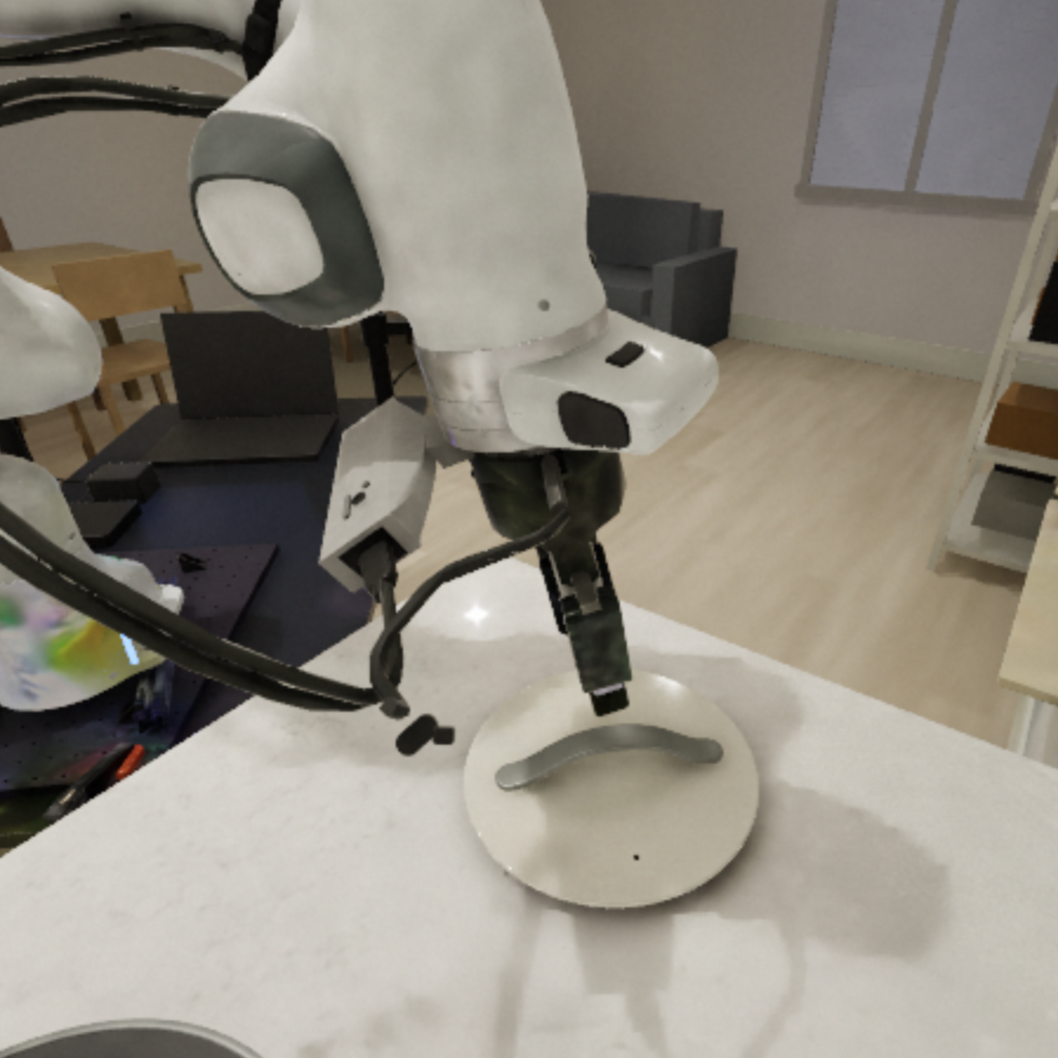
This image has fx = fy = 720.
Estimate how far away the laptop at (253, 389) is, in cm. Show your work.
Actual size: about 32.2 cm
Opposite edges: (174, 389), (336, 389)
Size in the image = 336 - 174 = 162 px
Depth = focal length * actual size / size in the image = 720 * 32.2 / 162 = 143.1 cm
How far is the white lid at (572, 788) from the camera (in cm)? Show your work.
Actual size: about 19.8 cm
Opposite edges: (464, 788), (758, 788)
Size in the image = 758 - 464 = 294 px
Depth = focal length * actual size / size in the image = 720 * 19.8 / 294 = 48.5 cm
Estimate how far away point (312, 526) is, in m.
1.142
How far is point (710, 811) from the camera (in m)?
0.469
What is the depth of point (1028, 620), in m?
1.213
